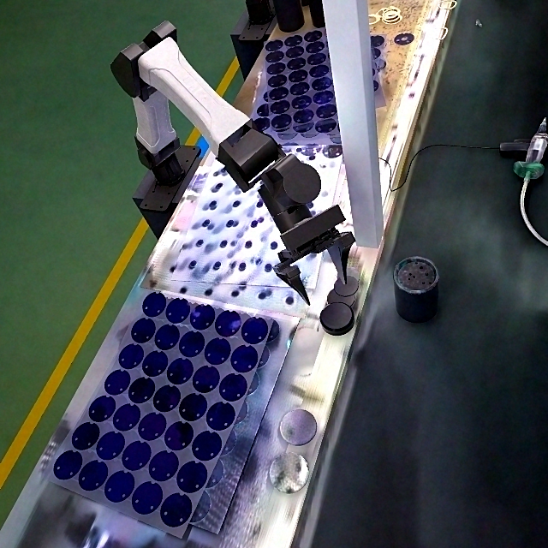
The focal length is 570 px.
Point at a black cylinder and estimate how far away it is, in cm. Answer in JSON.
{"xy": [412, 308], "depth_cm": 92.2}
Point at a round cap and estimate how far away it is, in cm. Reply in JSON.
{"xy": [295, 433], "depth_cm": 86.7}
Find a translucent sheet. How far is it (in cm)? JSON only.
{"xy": [291, 137], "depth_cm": 125.4}
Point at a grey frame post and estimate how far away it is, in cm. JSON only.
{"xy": [360, 98], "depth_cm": 78.1}
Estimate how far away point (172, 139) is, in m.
1.149
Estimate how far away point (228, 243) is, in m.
1.112
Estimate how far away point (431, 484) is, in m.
0.811
